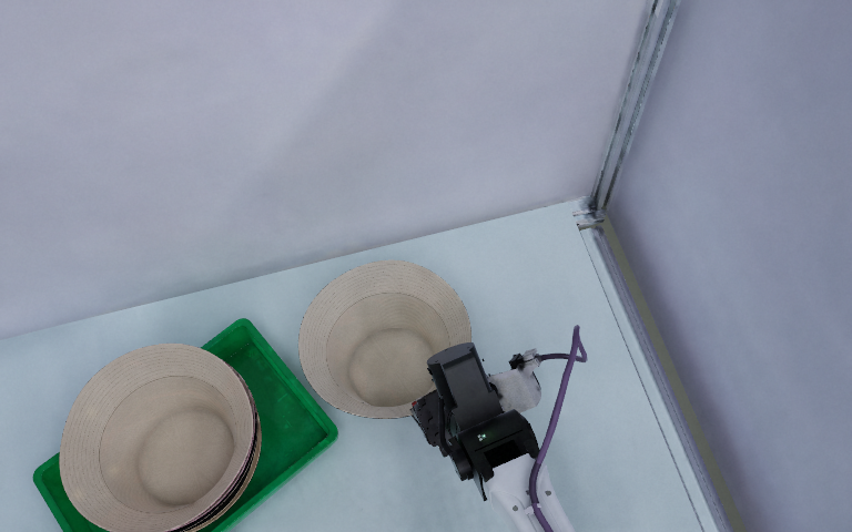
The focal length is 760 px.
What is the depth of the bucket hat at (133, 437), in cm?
98.1
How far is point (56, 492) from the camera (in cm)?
108.8
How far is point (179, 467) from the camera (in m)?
1.065
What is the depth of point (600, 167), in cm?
125.3
